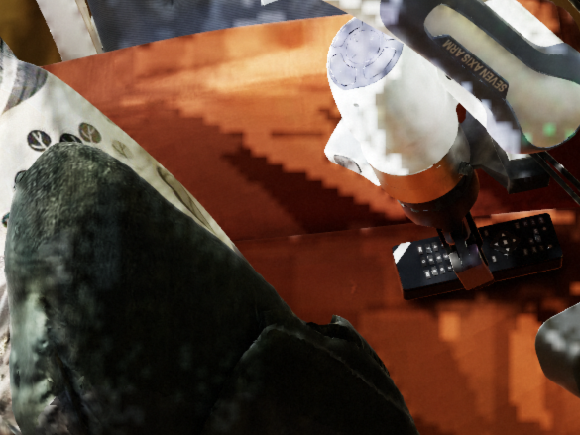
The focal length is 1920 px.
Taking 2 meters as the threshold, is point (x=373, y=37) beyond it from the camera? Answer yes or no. no
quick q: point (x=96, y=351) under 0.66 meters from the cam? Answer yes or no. no
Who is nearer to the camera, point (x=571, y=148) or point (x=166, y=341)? Point (x=166, y=341) is closer to the camera.
